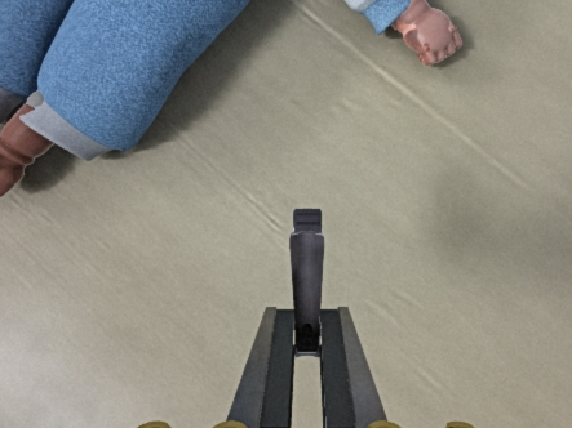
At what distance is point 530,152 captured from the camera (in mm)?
326

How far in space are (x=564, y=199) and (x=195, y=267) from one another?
0.285m

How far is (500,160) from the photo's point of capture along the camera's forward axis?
32.6 centimetres

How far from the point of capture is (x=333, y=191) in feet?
1.071

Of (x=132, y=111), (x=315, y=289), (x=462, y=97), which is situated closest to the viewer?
(x=315, y=289)

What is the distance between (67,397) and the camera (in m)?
0.308

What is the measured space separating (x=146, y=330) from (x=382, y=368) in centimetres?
17.1

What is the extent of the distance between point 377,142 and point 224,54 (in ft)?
0.472

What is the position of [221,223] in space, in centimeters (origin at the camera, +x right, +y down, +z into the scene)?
(-4.8, 0.7, 32.6)

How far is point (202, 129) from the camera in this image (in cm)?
33.9

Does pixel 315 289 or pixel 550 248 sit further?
pixel 550 248

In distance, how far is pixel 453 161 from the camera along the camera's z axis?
327 millimetres

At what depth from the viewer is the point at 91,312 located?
31.8cm

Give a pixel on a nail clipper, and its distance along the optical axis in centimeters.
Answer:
(301,245), 16.5 centimeters

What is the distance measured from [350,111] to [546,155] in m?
0.157

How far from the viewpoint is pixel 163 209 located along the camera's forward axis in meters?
0.329

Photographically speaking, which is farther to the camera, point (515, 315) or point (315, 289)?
point (515, 315)

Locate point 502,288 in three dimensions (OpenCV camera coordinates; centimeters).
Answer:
(16.0, 5.5, 30.8)
